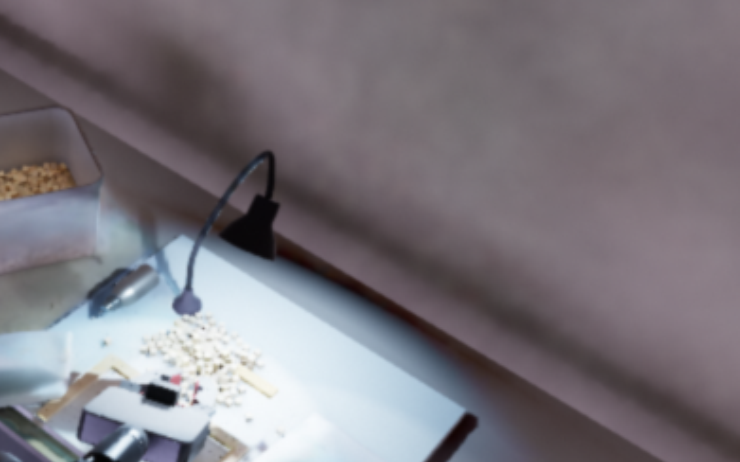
Looking at this photo, what's the depth of the tub at (8, 173)? (Unit: cm) A rough figure will do. Don't use digits. One hundred eighty-eight centimetres
Looking at this photo, what's the depth of the surface at (434, 180)? (Unit: cm) A rough figure will do. Don't use digits. One hundred eighty-nine centimetres
Looking at this photo, what's the depth of the surface at (619, 358)? (Unit: cm) A rough figure will do. Don't use digits. One hundred eighty-six centimetres
Looking at this photo, what's the depth of the surface at (322, 82)? (Unit: cm) A rough figure will do. Don't use digits. One hundred ninety-three centimetres
Looking at this photo, what's the depth of the surface at (422, 17)? (Unit: cm) A rough figure will do. Don't use digits. One hundred seventy-four centimetres
Looking at this photo, what's the depth of the surface at (638, 264)? (Unit: cm) A rough figure will do. Don't use digits. One hundred seventy-four centimetres
